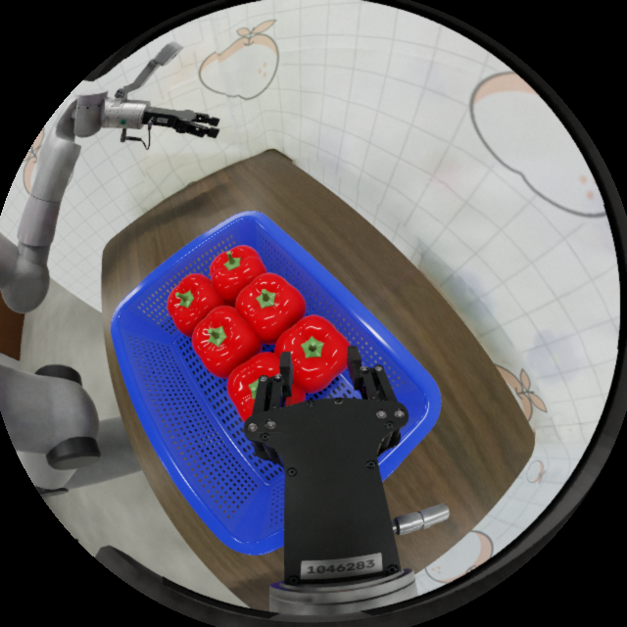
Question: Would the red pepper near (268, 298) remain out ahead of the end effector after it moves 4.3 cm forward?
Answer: yes

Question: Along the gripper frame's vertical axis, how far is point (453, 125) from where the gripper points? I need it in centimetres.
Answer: 25.1 cm up

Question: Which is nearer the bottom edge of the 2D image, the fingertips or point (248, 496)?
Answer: point (248, 496)

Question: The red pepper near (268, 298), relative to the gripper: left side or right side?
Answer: left

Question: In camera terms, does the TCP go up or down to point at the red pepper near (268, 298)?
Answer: up

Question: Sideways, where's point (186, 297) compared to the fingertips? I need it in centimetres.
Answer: 15.4 cm to the left

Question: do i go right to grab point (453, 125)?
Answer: yes

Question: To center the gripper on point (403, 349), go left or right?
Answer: right

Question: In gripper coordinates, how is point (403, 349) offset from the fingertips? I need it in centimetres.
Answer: 8.3 cm to the right, then 1.3 cm down, then 2.6 cm forward

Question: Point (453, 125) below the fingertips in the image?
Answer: no

